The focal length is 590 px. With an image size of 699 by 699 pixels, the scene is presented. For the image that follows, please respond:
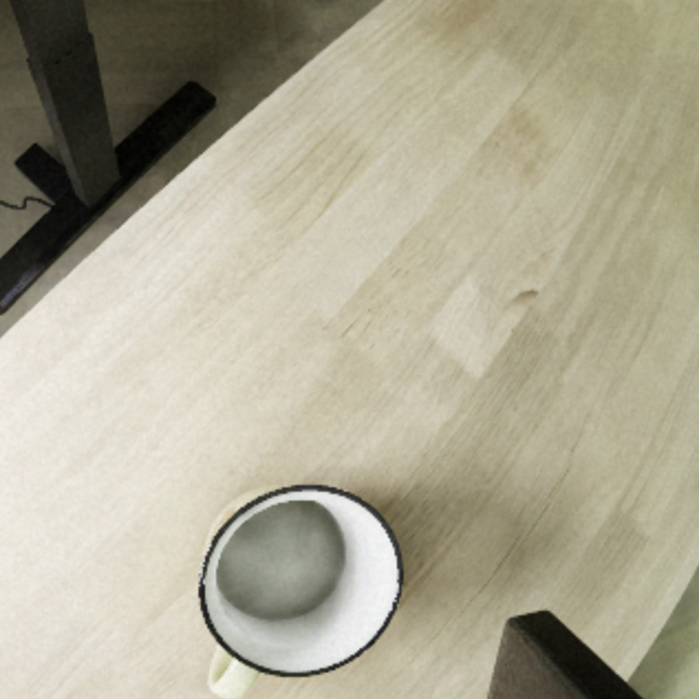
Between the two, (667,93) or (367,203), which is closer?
(367,203)

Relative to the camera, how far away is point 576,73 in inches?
18.87

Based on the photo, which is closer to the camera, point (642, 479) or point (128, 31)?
point (642, 479)

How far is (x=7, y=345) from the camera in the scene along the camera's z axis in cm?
31.9

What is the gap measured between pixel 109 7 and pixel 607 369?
1245 millimetres

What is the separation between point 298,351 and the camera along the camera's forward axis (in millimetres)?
369

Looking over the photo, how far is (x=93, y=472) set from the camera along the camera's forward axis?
323 millimetres

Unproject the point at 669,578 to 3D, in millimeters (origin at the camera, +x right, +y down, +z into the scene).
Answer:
(266, 192, 422)

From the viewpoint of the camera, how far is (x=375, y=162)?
15.96 inches

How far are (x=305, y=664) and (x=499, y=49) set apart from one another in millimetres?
473

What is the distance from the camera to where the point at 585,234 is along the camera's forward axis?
446 mm

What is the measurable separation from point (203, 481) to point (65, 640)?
0.438ft

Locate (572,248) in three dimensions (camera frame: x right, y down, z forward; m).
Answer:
(0.175, -0.072, 0.440)

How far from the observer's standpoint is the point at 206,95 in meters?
1.076

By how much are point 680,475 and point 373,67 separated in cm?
40.9

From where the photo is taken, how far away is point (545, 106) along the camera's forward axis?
460 mm
